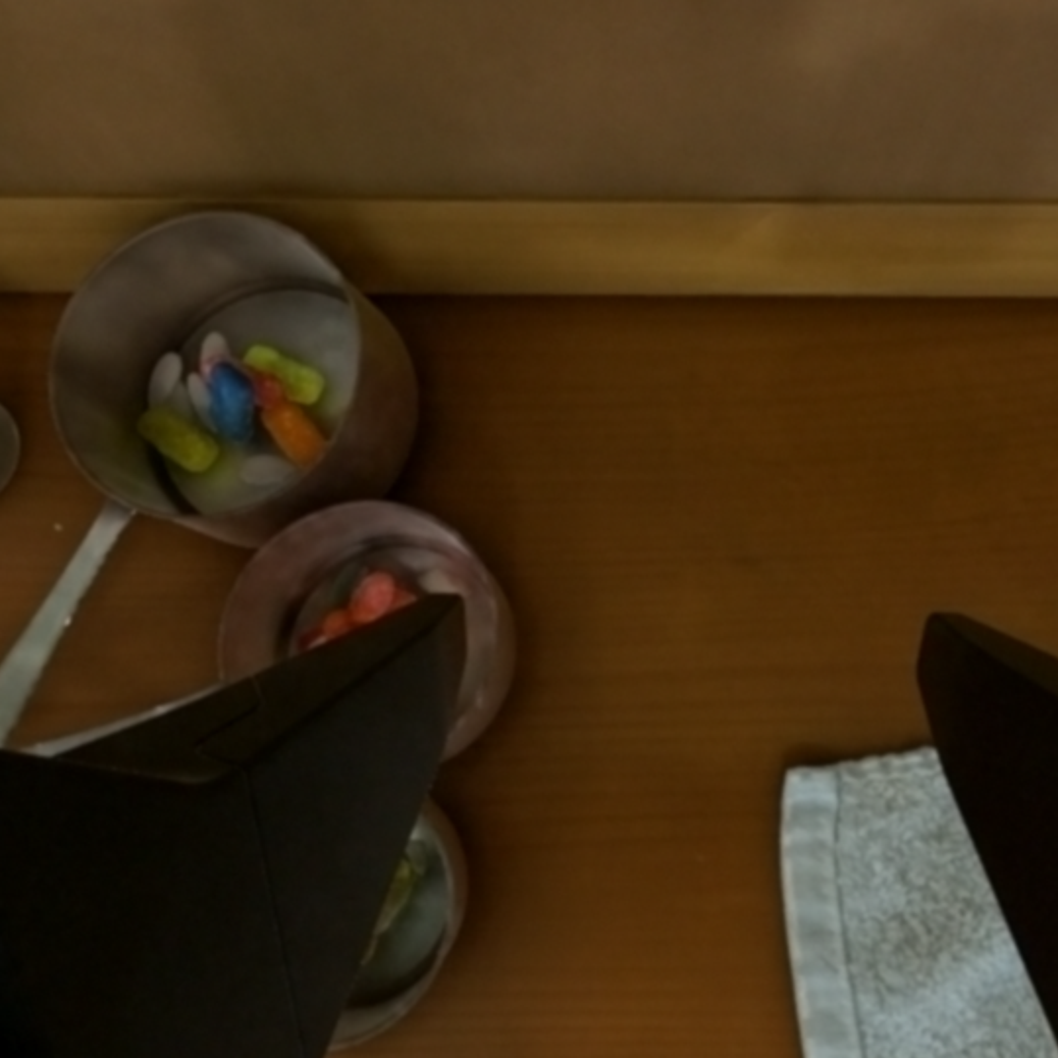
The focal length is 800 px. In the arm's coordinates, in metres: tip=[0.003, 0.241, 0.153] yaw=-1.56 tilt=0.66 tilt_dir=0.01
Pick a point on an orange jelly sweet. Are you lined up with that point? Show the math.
Orange jelly sweet: at (301, 440)
Where the gripper would land if lowered vertically: (661, 704)
Offset right in the image ≈ -0.109 m
Offset up in the image ≈ 0.071 m
Image right, in the arm's axes = (cos(yaw), sin(yaw)) = (cos(-1.56), sin(-1.56)) = (0.011, -1.000)
Image up, in the arm's axes = (-sin(yaw), cos(yaw)) = (1.000, 0.011)
Move = offset right × image right + offset up × image up = -0.109 × (0.011, -1.000) + 0.071 × (1.000, 0.011) = (0.070, 0.110) m
New position = tip + move = (0.003, 0.241) + (0.070, 0.110) = (0.073, 0.351) m
Distance to move = √(0.070² + 0.110²) = 0.130 m
Lined up (within 0.02 m)? 0.130 ≥ 0.02, so no
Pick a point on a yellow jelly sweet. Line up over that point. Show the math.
Yellow jelly sweet: at (177, 442)
Where the gripper would land if lowered vertically: (661, 704)
Offset right in the image ≈ -0.146 m
Offset up in the image ≈ 0.070 m
Image right, in the arm's axes = (cos(yaw), sin(yaw)) = (cos(-1.56), sin(-1.56)) = (0.011, -1.000)
Image up, in the arm's axes = (-sin(yaw), cos(yaw)) = (1.000, 0.011)
Move = offset right × image right + offset up × image up = -0.146 × (0.011, -1.000) + 0.070 × (1.000, 0.011) = (0.068, 0.147) m
New position = tip + move = (0.003, 0.241) + (0.068, 0.147) = (0.071, 0.388) m
Distance to move = √(0.068² + 0.147²) = 0.162 m
Lined up to begin with (within 0.02 m)? 0.162 ≥ 0.02, so no
